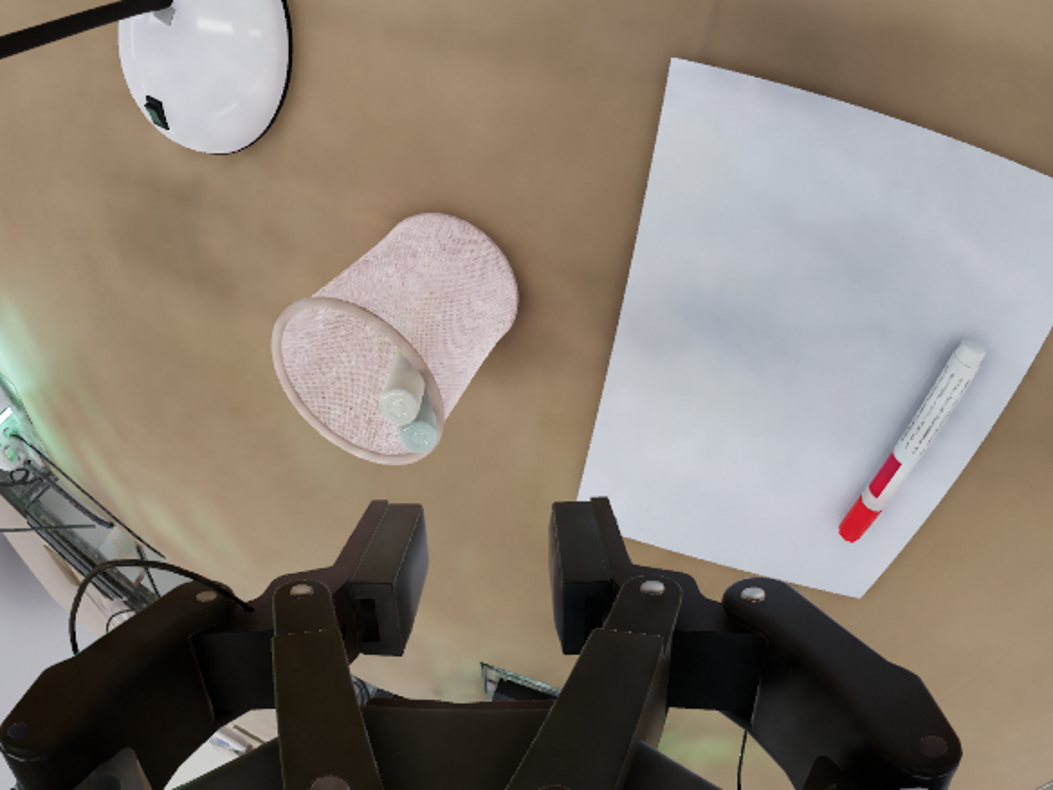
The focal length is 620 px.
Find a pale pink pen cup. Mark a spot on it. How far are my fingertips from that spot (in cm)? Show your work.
Where the fingertips would meet: pixel (489, 530), depth ≈ 16.7 cm
Pale pink pen cup: pixel (475, 318), depth ≈ 28.2 cm
Forward = object depth − fingertip depth = 28.2 − 16.7 = 11.5 cm
Right of the fingertips ≈ -1.4 cm
Down from the fingertips ≈ -5.7 cm
Distance = √(forward² + right² + down²) = √(11.5² + (-1.4)² + (-5.7)²) = 12.9 cm
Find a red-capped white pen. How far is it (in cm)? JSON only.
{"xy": [906, 446], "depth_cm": 27.3}
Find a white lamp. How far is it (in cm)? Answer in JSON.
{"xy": [204, 91], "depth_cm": 28.5}
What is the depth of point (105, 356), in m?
0.540
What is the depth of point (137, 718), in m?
0.072
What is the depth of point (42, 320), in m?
0.572
